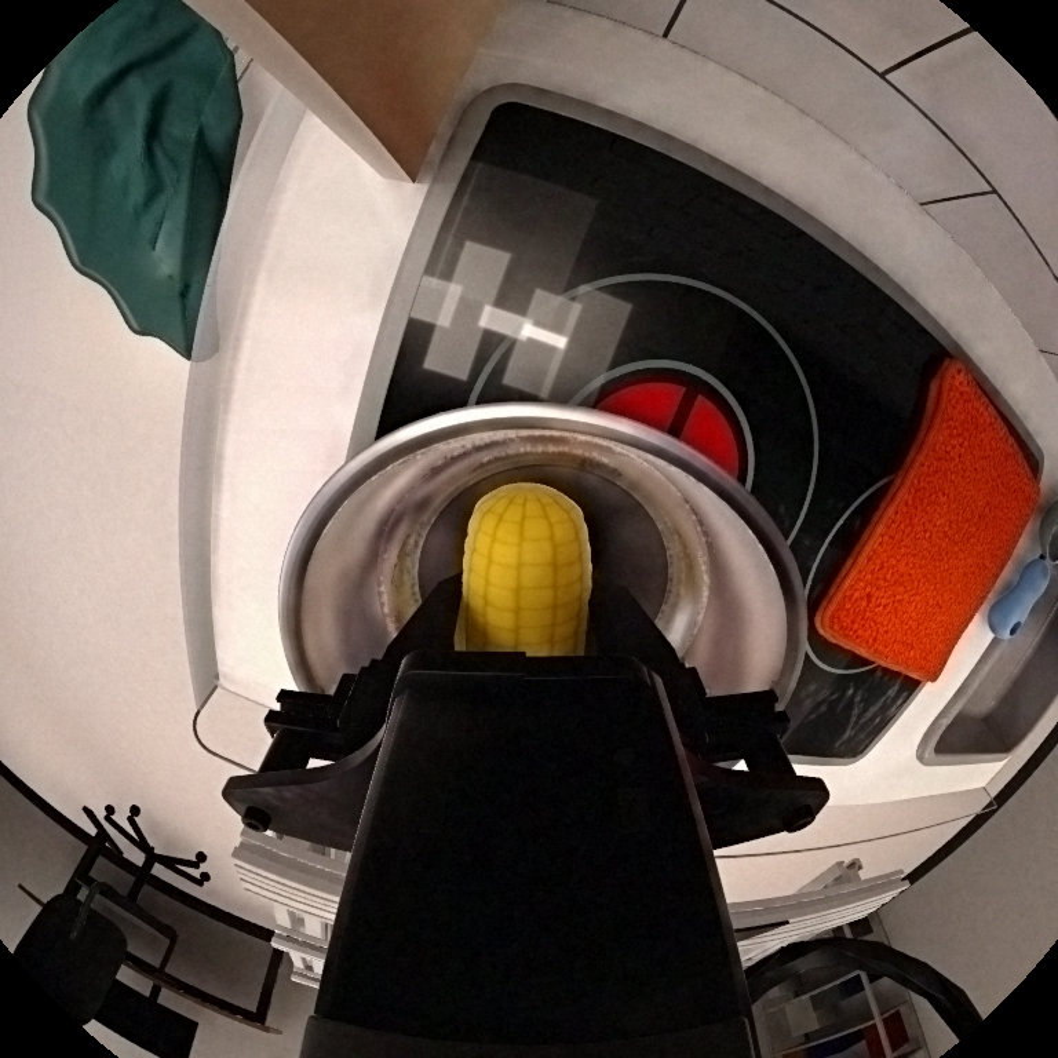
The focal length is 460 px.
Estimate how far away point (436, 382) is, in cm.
11.3
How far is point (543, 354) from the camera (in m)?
0.110
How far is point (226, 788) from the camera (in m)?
0.055
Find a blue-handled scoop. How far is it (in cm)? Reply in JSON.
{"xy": [1038, 577], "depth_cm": 12.5}
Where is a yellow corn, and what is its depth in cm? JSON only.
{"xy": [532, 571], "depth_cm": 8.7}
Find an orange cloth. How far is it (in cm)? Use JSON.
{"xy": [945, 536], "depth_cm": 12.3}
